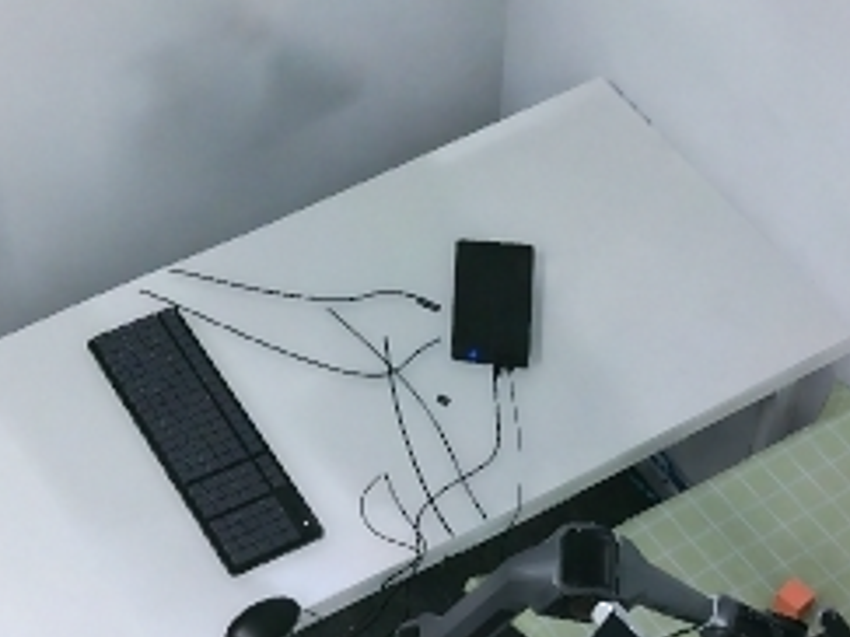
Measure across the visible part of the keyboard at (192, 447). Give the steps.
Actual span ~ 13.9 cm
Endpoints: (161, 467), (247, 413)
Span in pixels = sqrt((247 - 161)**2 + (467 - 413)**2) = 102 px
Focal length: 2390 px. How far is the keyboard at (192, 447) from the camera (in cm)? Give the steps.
Distance = focal length * actual span / span in pixels = 2390 * 13.9 / 102 = 325.7 cm
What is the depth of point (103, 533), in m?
3.079
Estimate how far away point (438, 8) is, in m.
3.750
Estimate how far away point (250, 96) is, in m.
3.648
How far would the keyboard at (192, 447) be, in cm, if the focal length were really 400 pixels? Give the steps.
Distance = focal length * actual span / span in pixels = 400 * 13.9 / 102 = 54.5 cm
